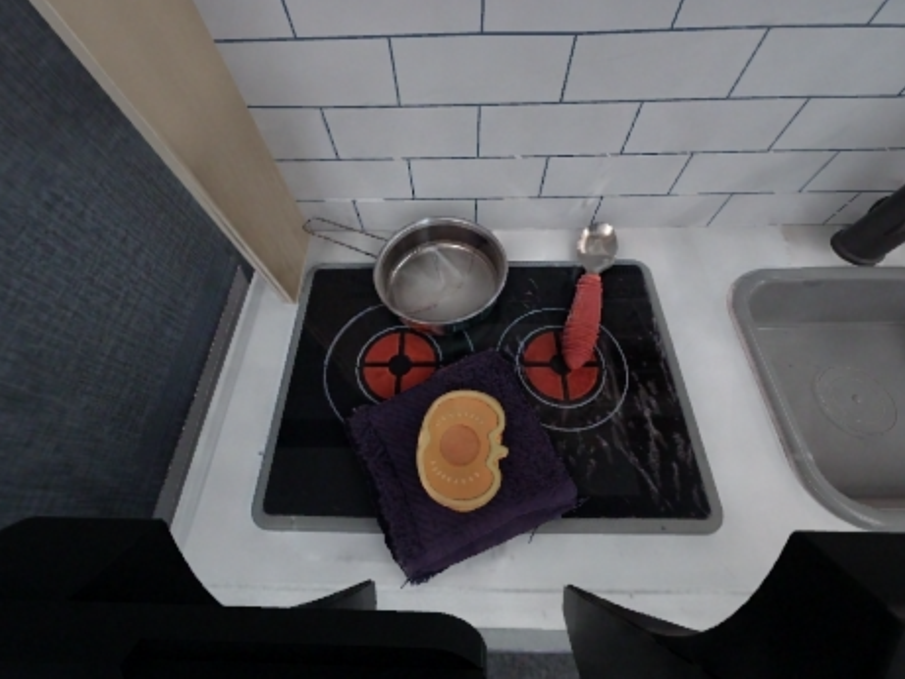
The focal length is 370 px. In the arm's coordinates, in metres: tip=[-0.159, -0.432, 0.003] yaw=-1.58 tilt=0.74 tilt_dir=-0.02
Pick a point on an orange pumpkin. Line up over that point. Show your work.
Orange pumpkin: at (444, 450)
Where the gripper would land: (468, 567)
Gap right in the picture ~ -0.013 m
Gap up in the picture ~ 0.057 m
Picture right, in the arm's axes = (cos(yaw), sin(yaw)) = (cos(-1.58), sin(-1.58)) = (-0.009, -1.000)
Picture up, in the arm's axes = (-sin(yaw), cos(yaw)) = (1.000, -0.009)
Move = gap right * picture right + gap up * picture up = -0.013 * (-0.009, -1.000) + 0.057 * (1.000, -0.009) = (0.057, 0.012) m
Target = tip + move = (-0.159, -0.432) + (0.057, 0.012) = (-0.102, -0.420) m
Distance to move = sqrt(0.057**2 + 0.012**2) = 0.058 m
Lined up before the move (within 0.02 m)? 0.058 >= 0.02, so no
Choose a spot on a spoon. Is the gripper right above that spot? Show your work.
Spoon: at (582, 344)
Where the gripper would land: (468, 567)
Gap right in the picture ~ 0.078 m
Gap up in the picture ~ 0.132 m
Picture right, in the arm's axes = (cos(yaw), sin(yaw)) = (cos(-1.58), sin(-1.58)) = (-0.009, -1.000)
Picture up, in the arm's axes = (-sin(yaw), cos(yaw)) = (1.000, -0.009)
Move = gap right * picture right + gap up * picture up = 0.078 * (-0.009, -1.000) + 0.132 * (1.000, -0.009) = (0.131, -0.079) m
Target = tip + move = (-0.159, -0.432) + (0.131, -0.079) = (-0.028, -0.511) m
Distance to move = sqrt(0.131**2 + (-0.079)**2) = 0.153 m
Lined up (within 0.02 m)? 0.153 >= 0.02, so no
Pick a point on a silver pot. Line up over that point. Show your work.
Silver pot: at (438, 299)
Where the gripper would land: (468, 567)
Gap right in the picture ~ -0.023 m
Gap up in the picture ~ 0.176 m
Picture right, in the arm's axes = (cos(yaw), sin(yaw)) = (cos(-1.58), sin(-1.58)) = (-0.009, -1.000)
Picture up, in the arm's axes = (-sin(yaw), cos(yaw)) = (1.000, -0.009)
Move = gap right * picture right + gap up * picture up = -0.023 * (-0.009, -1.000) + 0.176 * (1.000, -0.009) = (0.176, 0.021) m
Target = tip + move = (-0.159, -0.432) + (0.176, 0.021) = (0.017, -0.411) m
Distance to move = sqrt(0.176**2 + 0.021**2) = 0.177 m
Lined up before the move (within 0.02 m)? 0.177 >= 0.02, so no
